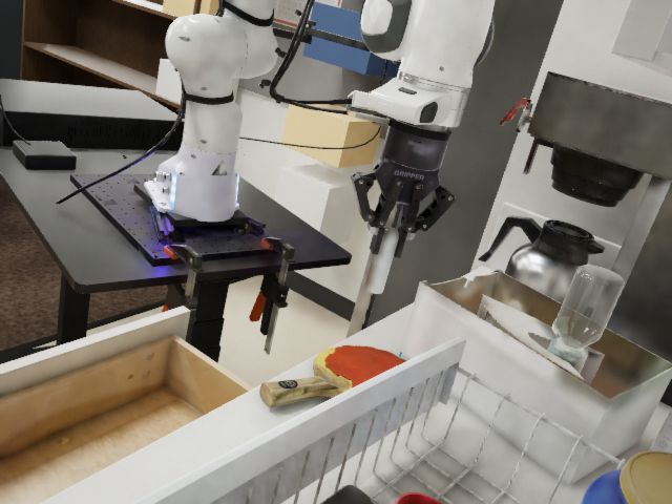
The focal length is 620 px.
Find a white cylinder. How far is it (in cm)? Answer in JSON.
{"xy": [378, 260], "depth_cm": 80.8}
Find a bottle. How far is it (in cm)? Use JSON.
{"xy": [572, 328], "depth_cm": 77.7}
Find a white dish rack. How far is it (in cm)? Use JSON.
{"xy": [242, 479], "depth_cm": 48.0}
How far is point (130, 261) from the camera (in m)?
1.117
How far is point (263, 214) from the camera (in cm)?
149.4
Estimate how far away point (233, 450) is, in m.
0.472
